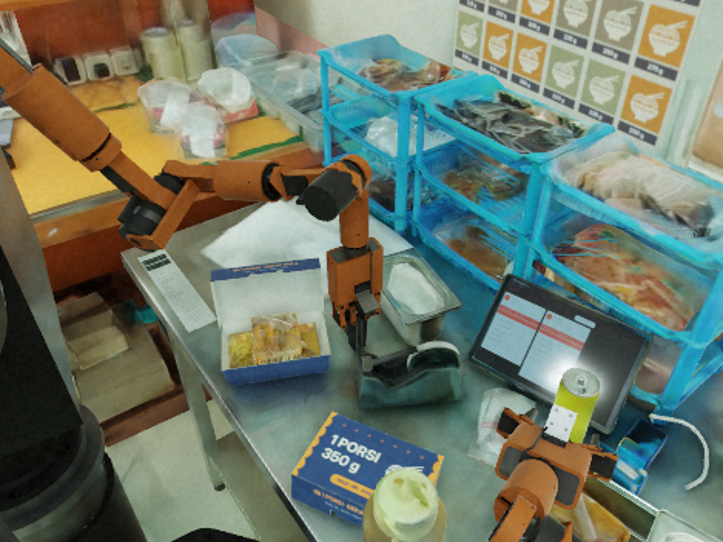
Input: Need depth of the blue basket rack located at column 335, row 57 from the camera.
Output: 129cm
Input: distance camera the plastic bag located at column 202, row 128
Output: 155cm
Input: From this vantage point, how far off is the food box located at column 298, row 285?
Output: 101cm
Input: depth of the tablet located at column 520, row 342
Output: 97cm
Input: Farther one, the surface at column 464, row 344 or the surface at column 222, row 74?
Output: the surface at column 222, row 74
Input: How much distance separates the camera from the surface at column 548, row 444?
Output: 64cm
Input: What's the z-distance of the surface at column 298, row 96 from the camera?
Output: 168cm
